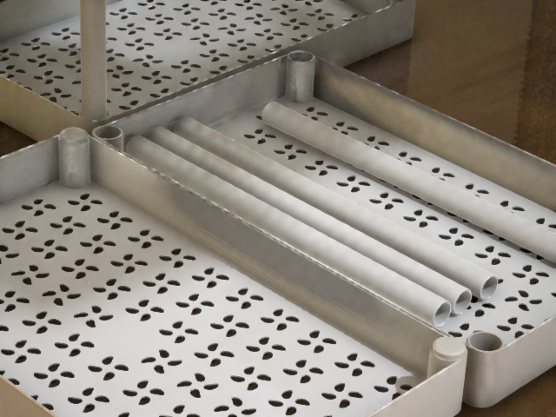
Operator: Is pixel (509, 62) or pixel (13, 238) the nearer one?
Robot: pixel (13, 238)
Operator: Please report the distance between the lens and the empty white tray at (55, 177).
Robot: around 104cm
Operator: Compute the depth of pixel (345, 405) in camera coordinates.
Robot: around 86cm
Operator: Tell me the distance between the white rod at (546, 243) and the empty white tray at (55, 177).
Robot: around 31cm
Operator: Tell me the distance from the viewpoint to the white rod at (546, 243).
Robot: around 97cm
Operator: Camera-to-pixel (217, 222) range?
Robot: around 96cm
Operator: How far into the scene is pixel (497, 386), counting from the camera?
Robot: around 86cm
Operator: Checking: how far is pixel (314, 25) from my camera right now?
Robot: around 126cm
